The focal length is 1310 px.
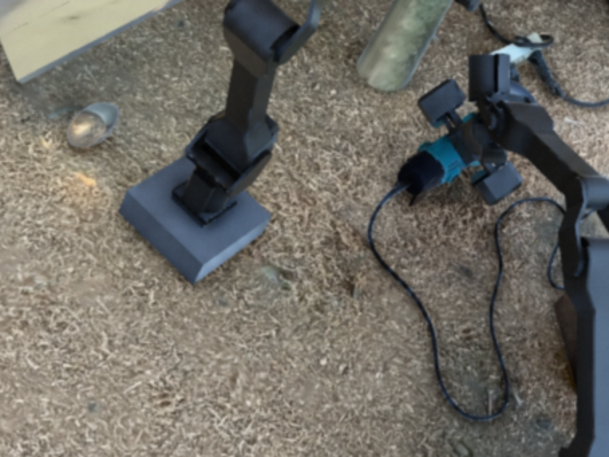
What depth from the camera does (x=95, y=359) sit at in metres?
1.576

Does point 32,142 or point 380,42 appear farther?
point 380,42

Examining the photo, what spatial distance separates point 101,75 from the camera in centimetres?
186.9

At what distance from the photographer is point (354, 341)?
1.717 metres

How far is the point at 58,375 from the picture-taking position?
154.5cm

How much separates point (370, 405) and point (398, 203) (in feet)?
1.158

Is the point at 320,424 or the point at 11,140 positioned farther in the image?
the point at 11,140

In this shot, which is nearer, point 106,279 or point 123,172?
point 106,279

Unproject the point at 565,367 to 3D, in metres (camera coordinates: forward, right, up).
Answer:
(1.811, 0.364, -0.194)

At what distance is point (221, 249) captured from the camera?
168.1 cm

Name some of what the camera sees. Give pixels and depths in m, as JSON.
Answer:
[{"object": "black cord", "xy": [463, 413], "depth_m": 1.701}]

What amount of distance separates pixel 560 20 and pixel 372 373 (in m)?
0.842

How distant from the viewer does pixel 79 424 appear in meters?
1.513

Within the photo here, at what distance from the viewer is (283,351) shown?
1.671 metres

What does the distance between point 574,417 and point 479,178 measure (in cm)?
36.6

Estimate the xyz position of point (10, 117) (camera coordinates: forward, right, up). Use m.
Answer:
(1.763, -0.394, 0.149)

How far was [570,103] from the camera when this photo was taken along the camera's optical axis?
211.7cm

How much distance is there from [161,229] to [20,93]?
30.1cm
